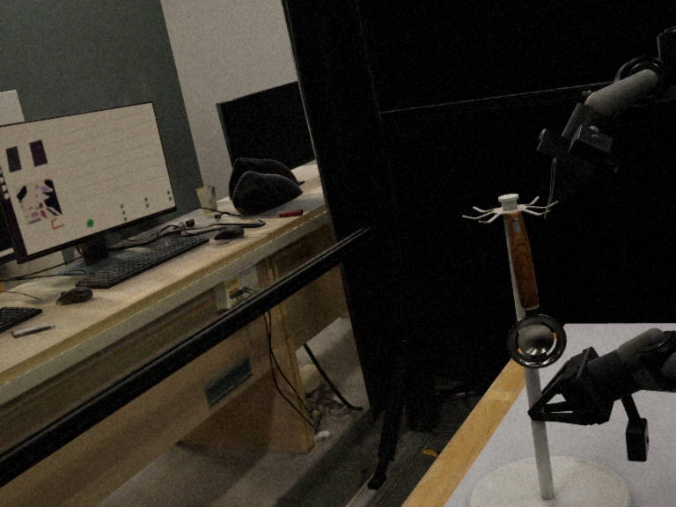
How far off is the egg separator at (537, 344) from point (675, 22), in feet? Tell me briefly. The estimated distance from the egg separator at (537, 344) to point (675, 22) is 5.1 feet.
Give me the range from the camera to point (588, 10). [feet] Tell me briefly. The depth of point (588, 10) is 7.5 feet.
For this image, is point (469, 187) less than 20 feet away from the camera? Yes.
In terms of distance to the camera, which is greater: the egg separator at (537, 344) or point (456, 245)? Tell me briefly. For the egg separator at (537, 344) versus point (456, 245), the deeper object is point (456, 245).
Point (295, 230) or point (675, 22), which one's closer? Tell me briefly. Between point (675, 22) and point (295, 230), the one more in the foreground is point (675, 22).
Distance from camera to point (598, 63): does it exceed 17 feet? No.
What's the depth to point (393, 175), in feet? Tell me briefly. The estimated depth of point (393, 175) from the camera is 8.1 feet.
